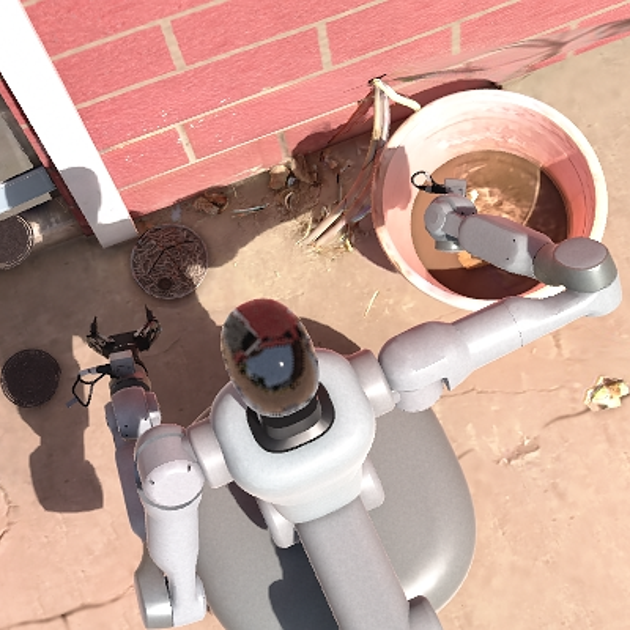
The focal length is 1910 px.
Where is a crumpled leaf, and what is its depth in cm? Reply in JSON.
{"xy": [604, 400], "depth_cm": 392.7}
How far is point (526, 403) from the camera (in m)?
3.935
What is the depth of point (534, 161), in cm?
404.8
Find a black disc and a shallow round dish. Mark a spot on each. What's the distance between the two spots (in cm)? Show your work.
Black disc: at (24, 375), depth ≈ 392.6 cm
Shallow round dish: at (188, 263), depth ≈ 398.7 cm
Offset in the image plane ≈ 40.2 cm
Depth offset = 398.7 − 392.6 = 6.1 cm
Straight-line distance = √(offset in the image plane² + depth offset²) = √(40.2² + 6.1²) = 40.7 cm
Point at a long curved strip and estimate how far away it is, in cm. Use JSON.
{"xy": [378, 104], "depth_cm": 383.9}
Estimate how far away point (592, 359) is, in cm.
396.0
